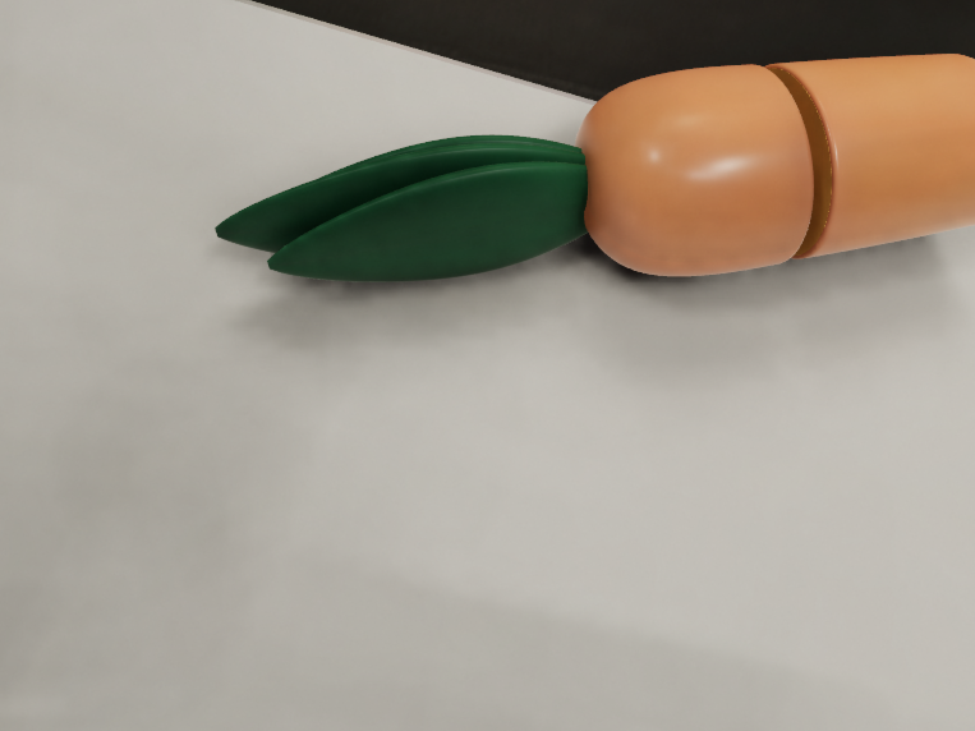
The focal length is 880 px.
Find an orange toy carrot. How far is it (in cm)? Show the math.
Position in the image: (676, 139)
Edge pixels: (216, 232), (811, 158)
Apparent size = √((811 − 216)² + (232 − 158)²) = 600 px
True size ≈ 9.9 cm
Distance from the camera = focal length × true size ÷ apparent size = 880 × 9.9 ÷ 600 = 14.5 cm
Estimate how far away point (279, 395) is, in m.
0.15
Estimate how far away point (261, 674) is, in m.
0.13
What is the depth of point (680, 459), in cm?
15.2
